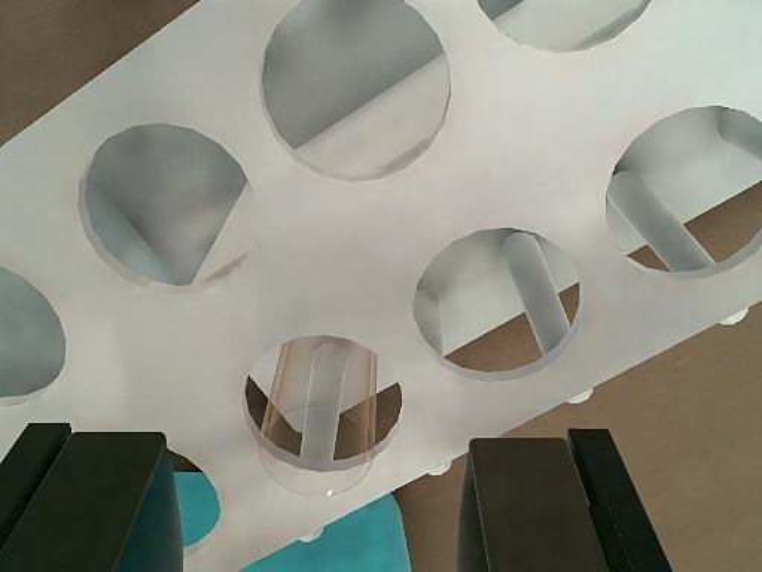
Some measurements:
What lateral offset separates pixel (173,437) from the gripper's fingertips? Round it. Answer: I'd say 1 inch left.
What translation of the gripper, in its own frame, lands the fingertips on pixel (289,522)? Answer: It's 0.3 inches to the left, 0.8 inches down and 0.8 inches forward.
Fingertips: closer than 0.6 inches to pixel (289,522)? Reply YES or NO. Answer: NO
